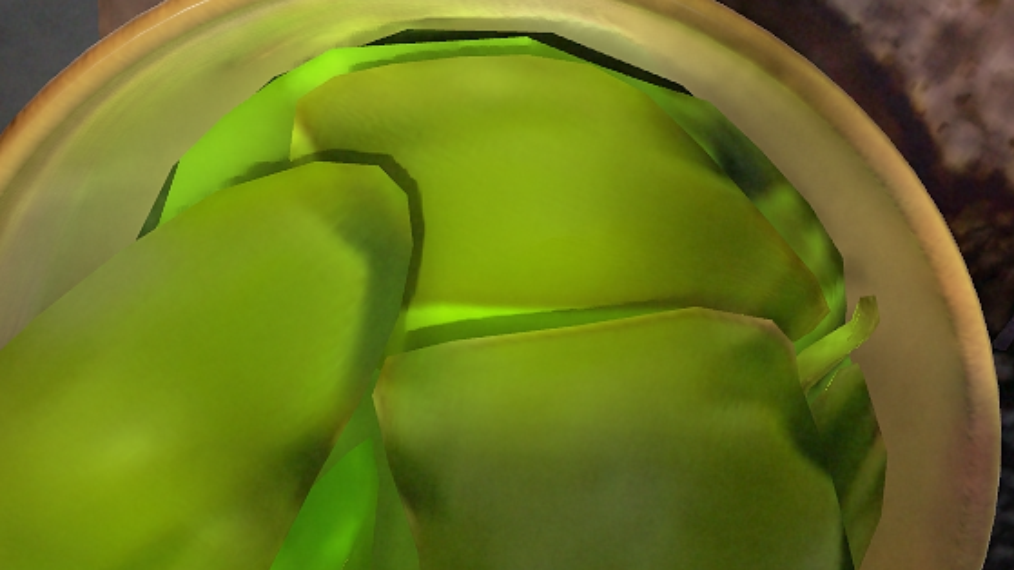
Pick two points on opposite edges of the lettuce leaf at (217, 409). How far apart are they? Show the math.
Real size ≈ 3.3 cm
Edge pixels: (103, 264), (299, 513)
Size in pixels = √((299 − 103)² + (513 − 264)²) = 317 px
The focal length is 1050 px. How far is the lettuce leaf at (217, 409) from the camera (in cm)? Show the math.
Depth = focal length × real size ÷ size in pixels = 1050 × 3.3 ÷ 317 = 10.9 cm
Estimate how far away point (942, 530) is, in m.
0.119
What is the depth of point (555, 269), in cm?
11.2
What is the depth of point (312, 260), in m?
0.106
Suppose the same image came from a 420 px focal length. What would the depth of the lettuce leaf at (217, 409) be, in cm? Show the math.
Depth = focal length × real size ÷ size in pixels = 420 × 3.3 ÷ 317 = 4.4 cm
